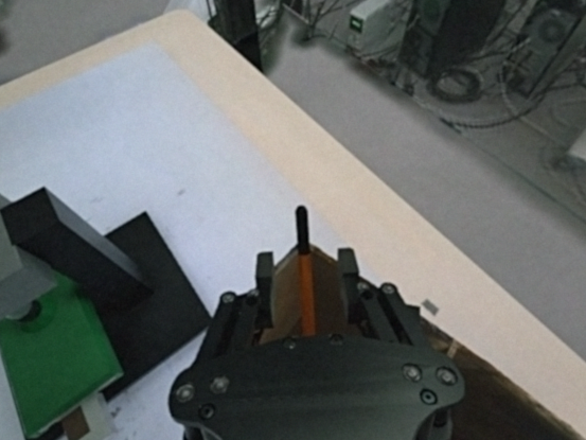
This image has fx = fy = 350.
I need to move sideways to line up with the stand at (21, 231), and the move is 16.6 cm left.
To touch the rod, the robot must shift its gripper 0.1 cm left, 1.6 cm up and 2.3 cm forward.
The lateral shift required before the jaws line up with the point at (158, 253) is 14.2 cm left.
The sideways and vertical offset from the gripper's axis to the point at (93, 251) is 14.5 cm left and 4.1 cm down.
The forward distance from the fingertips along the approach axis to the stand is 4.6 cm.
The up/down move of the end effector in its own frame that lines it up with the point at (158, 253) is 11.4 cm down.
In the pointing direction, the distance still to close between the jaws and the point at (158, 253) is 15.9 cm.
